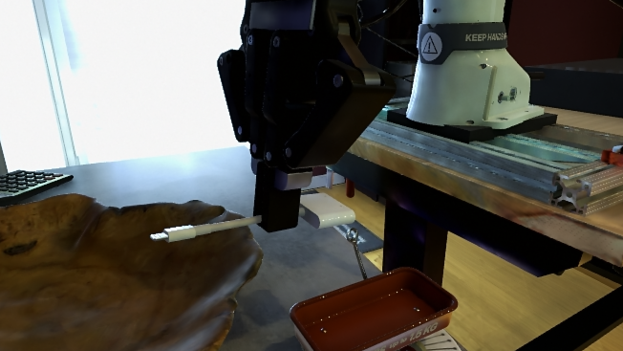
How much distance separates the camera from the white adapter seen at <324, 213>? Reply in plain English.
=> The image puts the white adapter seen at <324, 213> at a depth of 23.1 cm.
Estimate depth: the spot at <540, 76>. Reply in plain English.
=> In camera coordinates, the spot at <540, 76> has a depth of 88.3 cm.
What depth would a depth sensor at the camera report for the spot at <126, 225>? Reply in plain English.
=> The estimated depth of the spot at <126, 225> from the camera is 36.9 cm.
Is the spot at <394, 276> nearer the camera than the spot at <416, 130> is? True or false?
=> True
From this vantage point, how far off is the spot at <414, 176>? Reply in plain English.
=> The spot at <414, 176> lies at roughly 60.4 cm from the camera.
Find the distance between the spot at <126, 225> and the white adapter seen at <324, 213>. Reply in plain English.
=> The distance separating the spot at <126, 225> and the white adapter seen at <324, 213> is roughly 22.8 cm.
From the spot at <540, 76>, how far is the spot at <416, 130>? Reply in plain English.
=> The straight-line distance between the spot at <540, 76> and the spot at <416, 130> is 46.3 cm.
